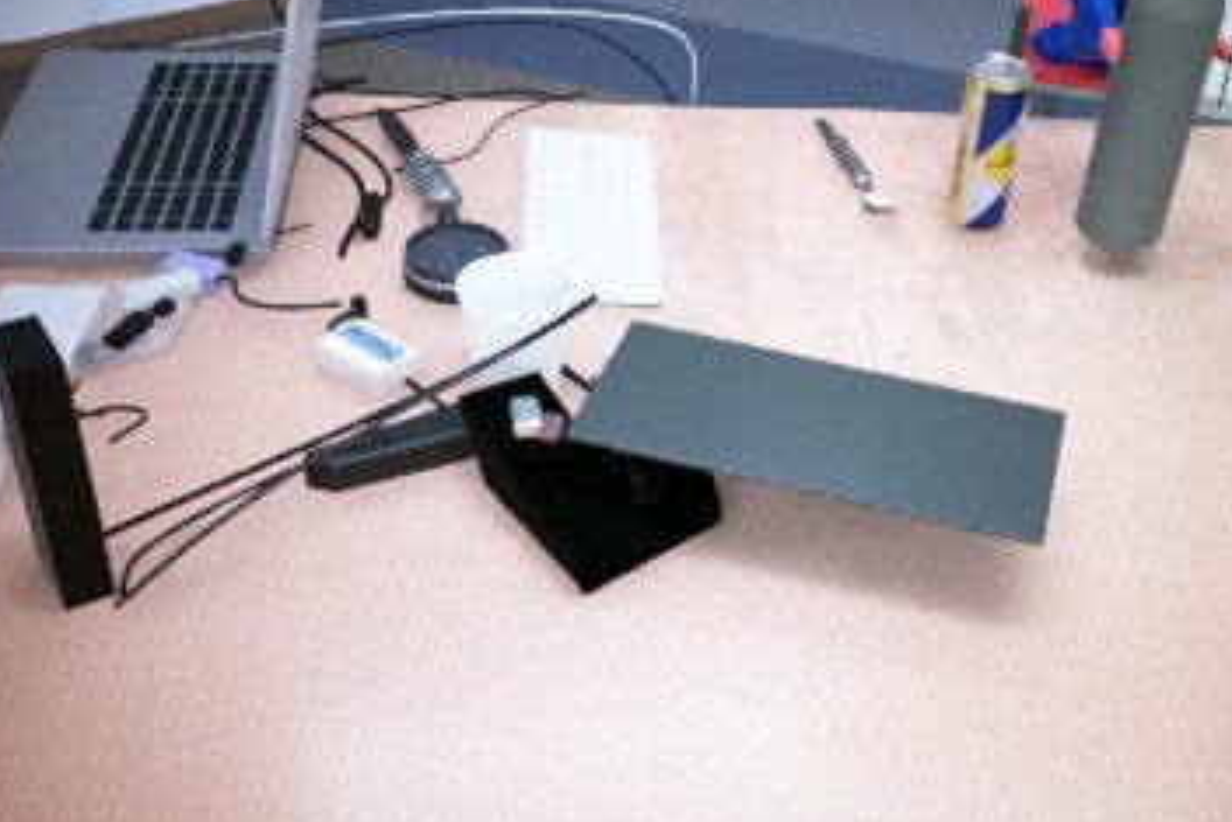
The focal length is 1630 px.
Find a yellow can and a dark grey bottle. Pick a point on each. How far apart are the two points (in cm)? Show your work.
Yellow can: at (992, 180), depth: about 135.0 cm
Dark grey bottle: at (1167, 110), depth: about 125.1 cm
Offset in the image plane: about 12.5 cm
Depth offset = 135.0 - 125.1 = 9.9 cm
Total distance = sqrt(offset in the image plane^2 + depth offset^2) = sqrt(12.5^2 + 9.9^2) = 15.9 cm
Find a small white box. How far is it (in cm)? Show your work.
Location: (362, 348)
Edge pixels: (329, 335), (402, 377)
Span in pixels = sqrt((402 - 329)^2 + (377 - 335)^2) = 84 px
Physical span: about 6.3 cm
Depth = focal length * physical span / span in pixels = 1630 * 6.3 / 84 = 122.2 cm
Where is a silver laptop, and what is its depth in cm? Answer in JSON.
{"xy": [117, 169], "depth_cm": 133.0}
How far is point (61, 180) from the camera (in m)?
1.314
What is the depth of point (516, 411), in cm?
100.7
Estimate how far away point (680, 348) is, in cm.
109.5
